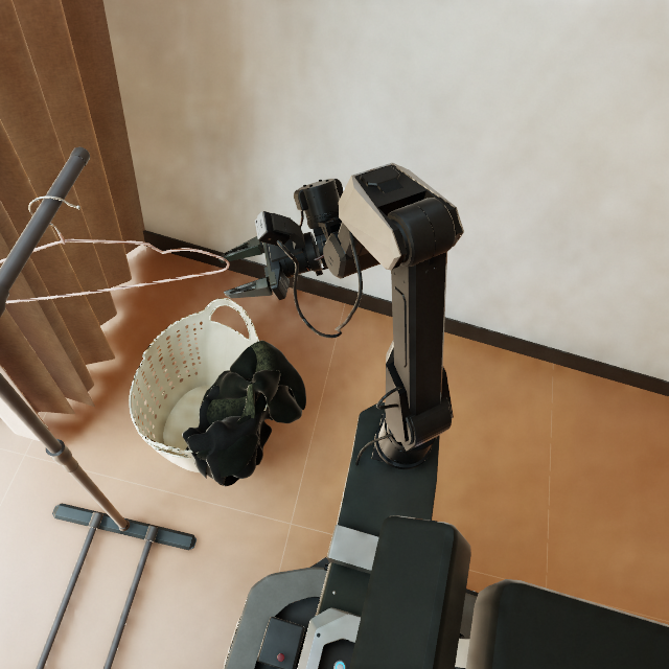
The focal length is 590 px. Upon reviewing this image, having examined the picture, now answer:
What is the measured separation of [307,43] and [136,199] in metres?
0.811

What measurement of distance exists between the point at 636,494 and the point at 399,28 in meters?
1.569

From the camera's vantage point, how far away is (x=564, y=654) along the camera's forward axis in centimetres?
34.2

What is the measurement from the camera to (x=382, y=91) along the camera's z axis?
4.215 feet

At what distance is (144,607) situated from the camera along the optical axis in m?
1.501

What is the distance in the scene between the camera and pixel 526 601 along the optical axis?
1.164ft

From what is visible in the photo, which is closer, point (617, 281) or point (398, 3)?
point (398, 3)

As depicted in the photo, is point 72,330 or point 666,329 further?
point 666,329

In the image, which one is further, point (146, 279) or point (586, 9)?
point (146, 279)

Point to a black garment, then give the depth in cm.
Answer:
(261, 370), 144.9 cm

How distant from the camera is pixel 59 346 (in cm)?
134.7

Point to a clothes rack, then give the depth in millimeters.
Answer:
[171, 537], 1572 millimeters

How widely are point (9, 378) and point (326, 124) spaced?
0.901 metres

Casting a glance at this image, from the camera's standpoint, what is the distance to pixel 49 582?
1.492m

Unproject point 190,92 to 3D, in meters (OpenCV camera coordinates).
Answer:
(-0.344, -0.579, 1.405)

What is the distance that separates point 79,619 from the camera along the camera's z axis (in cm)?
146.6

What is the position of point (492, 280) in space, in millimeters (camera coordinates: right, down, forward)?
(473, -161, 1755)

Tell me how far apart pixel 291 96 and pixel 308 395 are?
0.891 metres

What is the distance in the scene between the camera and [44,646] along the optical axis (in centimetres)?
139.8

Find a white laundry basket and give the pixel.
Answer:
[186, 394]

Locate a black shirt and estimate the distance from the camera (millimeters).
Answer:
[198, 437], 1365 millimeters
